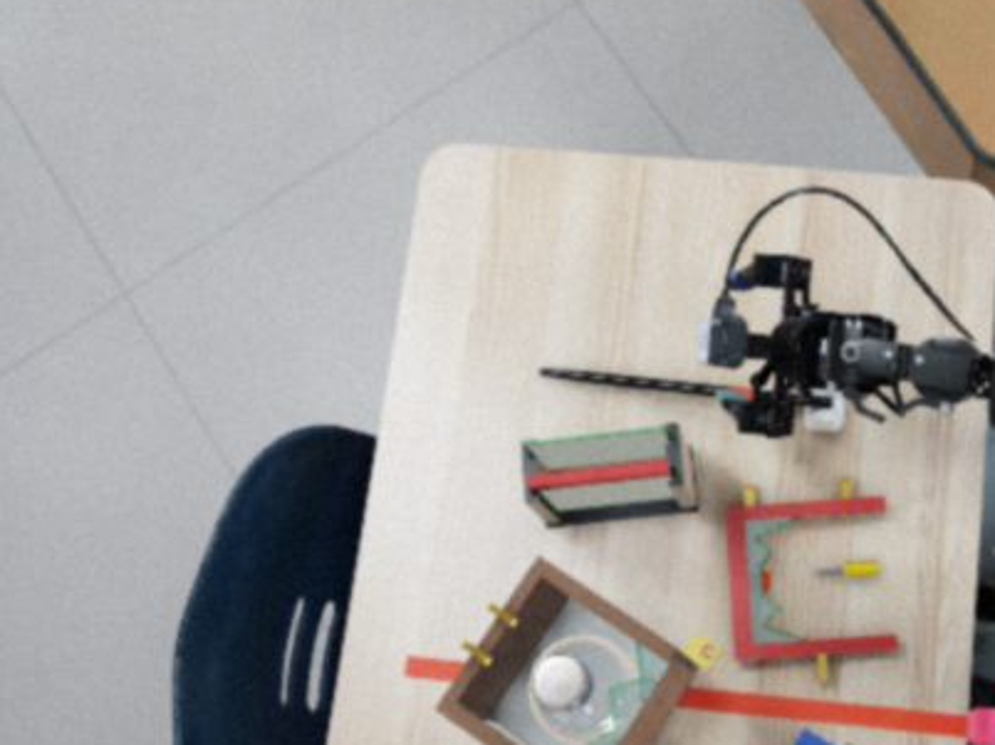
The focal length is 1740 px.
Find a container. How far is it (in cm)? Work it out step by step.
Location: (555, 691)
Endpoints: (535, 696), (588, 669)
Apparent size = √((588 - 535)² + (696 - 669)²) = 59 px
Physical size ≈ 4.9 cm
Depth = focal length × physical size / apparent size = 1740 × 4.9 / 59 = 144.5 cm
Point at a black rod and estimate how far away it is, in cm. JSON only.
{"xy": [669, 387], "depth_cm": 171.7}
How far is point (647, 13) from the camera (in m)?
2.657
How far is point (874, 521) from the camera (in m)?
1.686
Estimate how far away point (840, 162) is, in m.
2.566
